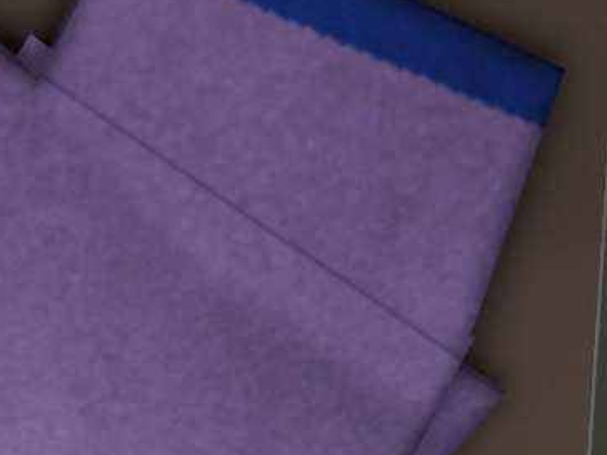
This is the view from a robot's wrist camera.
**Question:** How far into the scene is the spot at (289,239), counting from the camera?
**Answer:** 30.4 cm

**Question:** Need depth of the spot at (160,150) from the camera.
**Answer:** 29.5 cm

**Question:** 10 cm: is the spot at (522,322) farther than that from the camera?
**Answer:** yes

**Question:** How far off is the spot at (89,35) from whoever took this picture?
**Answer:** 28.7 cm

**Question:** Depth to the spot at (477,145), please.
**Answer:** 30.3 cm

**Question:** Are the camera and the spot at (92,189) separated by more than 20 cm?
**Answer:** yes

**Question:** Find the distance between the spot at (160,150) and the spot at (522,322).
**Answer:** 10.2 cm

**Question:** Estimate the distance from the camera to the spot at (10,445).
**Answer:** 31.6 cm

